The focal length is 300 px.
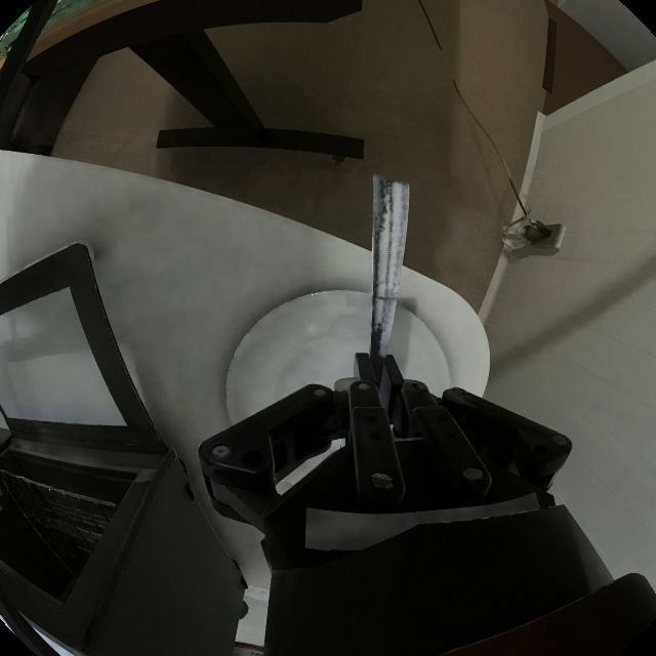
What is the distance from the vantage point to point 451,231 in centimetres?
90.8

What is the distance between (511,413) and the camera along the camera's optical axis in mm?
100

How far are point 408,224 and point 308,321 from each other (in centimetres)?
81.9

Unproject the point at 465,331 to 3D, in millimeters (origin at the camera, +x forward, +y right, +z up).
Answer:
(218, 107, -3)

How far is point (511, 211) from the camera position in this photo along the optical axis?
34.90 inches

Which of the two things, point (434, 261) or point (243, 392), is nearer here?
point (243, 392)

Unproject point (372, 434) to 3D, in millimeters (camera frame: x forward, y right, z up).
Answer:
(84, 13, -31)

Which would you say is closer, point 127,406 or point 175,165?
point 127,406

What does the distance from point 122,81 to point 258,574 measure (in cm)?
160.5

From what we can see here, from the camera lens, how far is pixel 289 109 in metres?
0.81

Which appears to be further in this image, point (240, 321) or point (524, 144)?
point (524, 144)

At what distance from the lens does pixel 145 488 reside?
180 mm

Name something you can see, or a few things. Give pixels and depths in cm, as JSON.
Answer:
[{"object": "silver fork", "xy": [397, 212], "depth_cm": 13.5}]

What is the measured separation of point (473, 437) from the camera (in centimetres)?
11.4

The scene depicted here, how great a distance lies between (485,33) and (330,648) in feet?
5.17

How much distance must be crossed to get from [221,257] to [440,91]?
1.09m

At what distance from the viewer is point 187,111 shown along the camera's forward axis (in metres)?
0.80

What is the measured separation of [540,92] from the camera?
0.76 m
